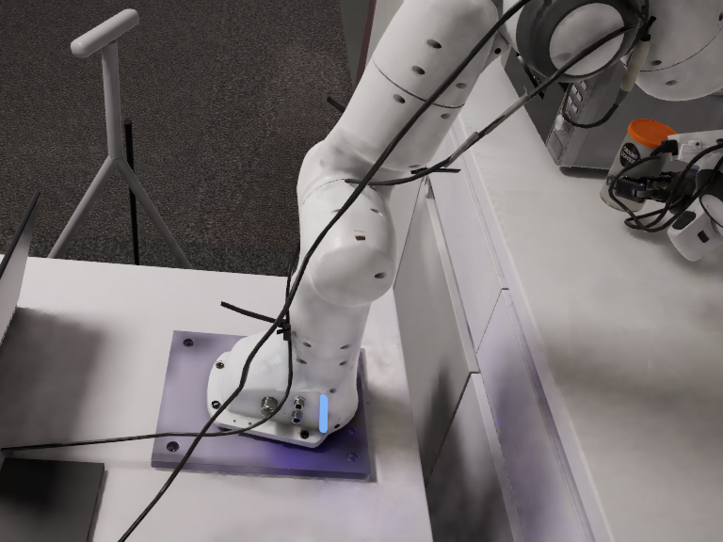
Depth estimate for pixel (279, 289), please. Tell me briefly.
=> Around 130.1 centimeters.
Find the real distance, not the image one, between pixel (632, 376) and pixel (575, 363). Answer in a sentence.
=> It's about 7.7 centimeters.
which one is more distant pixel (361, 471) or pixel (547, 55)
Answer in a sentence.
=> My answer is pixel (361, 471).
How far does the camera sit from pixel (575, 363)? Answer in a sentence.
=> That's 101.8 centimeters.
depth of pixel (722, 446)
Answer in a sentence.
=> Its depth is about 95.0 centimeters.
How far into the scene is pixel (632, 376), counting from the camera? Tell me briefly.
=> 101.7 centimeters or so.
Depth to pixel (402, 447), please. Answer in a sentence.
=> The depth is 108.6 centimeters.
